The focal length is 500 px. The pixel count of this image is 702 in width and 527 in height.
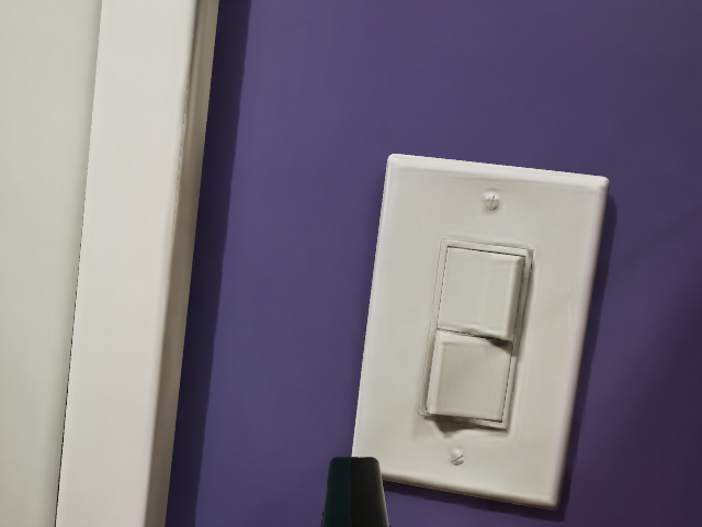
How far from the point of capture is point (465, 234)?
18.5 cm

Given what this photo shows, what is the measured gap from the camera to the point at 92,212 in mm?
193

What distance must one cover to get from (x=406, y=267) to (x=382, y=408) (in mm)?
55

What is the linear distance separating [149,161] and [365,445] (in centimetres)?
13.6

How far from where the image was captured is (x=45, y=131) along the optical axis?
8.40 inches

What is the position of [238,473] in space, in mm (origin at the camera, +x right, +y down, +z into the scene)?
(-47, 88, 210)

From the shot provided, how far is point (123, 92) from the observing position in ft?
0.620

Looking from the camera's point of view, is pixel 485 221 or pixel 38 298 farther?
pixel 38 298

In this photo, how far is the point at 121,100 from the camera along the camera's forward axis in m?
0.189

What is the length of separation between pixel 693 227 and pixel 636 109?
48mm

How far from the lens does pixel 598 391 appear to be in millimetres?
191

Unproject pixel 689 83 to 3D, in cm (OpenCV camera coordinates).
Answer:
(12.3, -6.5, 18.2)

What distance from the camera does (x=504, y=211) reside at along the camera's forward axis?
0.183 meters

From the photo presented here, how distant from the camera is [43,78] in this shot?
0.697 ft

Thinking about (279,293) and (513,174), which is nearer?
(513,174)

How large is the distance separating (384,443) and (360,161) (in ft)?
0.360
